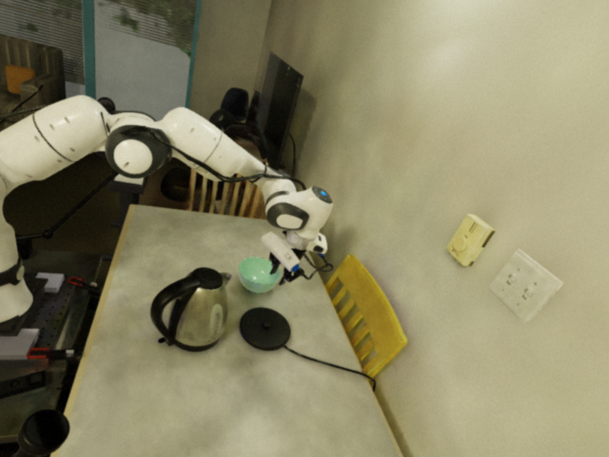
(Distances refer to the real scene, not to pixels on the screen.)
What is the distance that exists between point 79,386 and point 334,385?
631 millimetres

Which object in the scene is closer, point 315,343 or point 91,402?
point 91,402

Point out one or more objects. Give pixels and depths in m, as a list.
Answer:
- mint green bowl (260, 271): 1.226 m
- wooden chair (384, 321): 1.062 m

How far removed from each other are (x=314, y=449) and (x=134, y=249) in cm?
85.6

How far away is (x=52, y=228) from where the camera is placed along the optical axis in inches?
39.99

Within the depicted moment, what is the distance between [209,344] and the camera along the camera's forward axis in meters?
0.889

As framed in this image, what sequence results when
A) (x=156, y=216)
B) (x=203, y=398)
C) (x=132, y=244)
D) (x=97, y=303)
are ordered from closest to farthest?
1. (x=203, y=398)
2. (x=97, y=303)
3. (x=132, y=244)
4. (x=156, y=216)

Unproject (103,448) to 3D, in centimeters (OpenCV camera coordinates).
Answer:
(-40.0, 43.8, 64.0)

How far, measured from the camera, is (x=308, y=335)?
1.065 m

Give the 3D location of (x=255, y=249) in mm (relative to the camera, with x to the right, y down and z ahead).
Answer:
(-205, 86, 1380)

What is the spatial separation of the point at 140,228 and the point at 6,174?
62.5 centimetres

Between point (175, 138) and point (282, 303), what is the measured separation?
0.676m

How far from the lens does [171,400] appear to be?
76.0 cm

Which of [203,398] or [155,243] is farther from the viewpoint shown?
[155,243]

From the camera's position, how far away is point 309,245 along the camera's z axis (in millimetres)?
968

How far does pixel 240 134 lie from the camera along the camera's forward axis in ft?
7.588

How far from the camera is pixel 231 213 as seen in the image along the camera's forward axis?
197.3 centimetres

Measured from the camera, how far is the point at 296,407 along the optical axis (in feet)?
2.776
